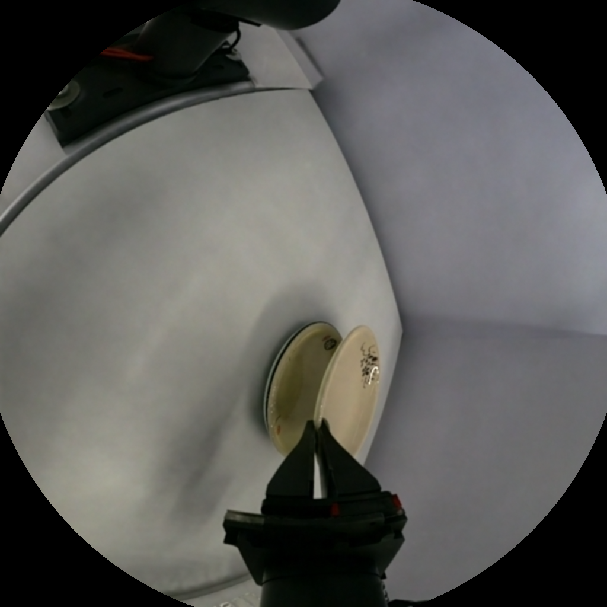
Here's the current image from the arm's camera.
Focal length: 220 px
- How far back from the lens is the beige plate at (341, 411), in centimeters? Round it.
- 20 cm.
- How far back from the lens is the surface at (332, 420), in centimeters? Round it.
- 19 cm.
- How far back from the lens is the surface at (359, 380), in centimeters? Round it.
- 24 cm.
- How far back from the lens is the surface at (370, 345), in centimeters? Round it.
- 24 cm.
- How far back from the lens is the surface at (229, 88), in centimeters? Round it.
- 14 cm.
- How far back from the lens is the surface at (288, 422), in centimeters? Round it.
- 20 cm.
